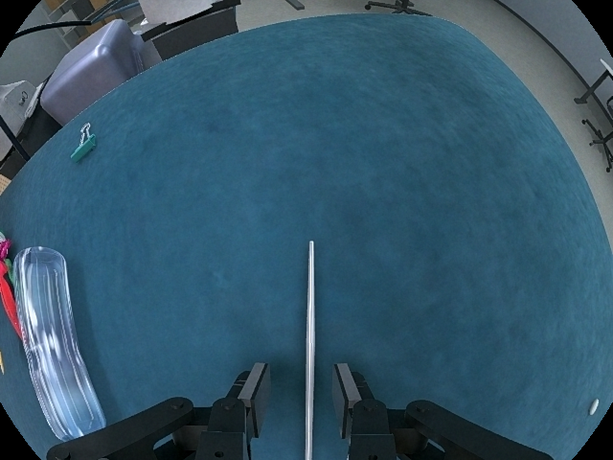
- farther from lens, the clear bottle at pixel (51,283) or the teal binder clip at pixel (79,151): The teal binder clip
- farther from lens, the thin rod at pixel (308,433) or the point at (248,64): The point at (248,64)
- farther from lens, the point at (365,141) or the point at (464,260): The point at (365,141)
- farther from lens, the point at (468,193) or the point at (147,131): The point at (147,131)
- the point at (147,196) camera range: 15.8 cm
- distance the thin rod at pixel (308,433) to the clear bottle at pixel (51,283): 21.0 cm
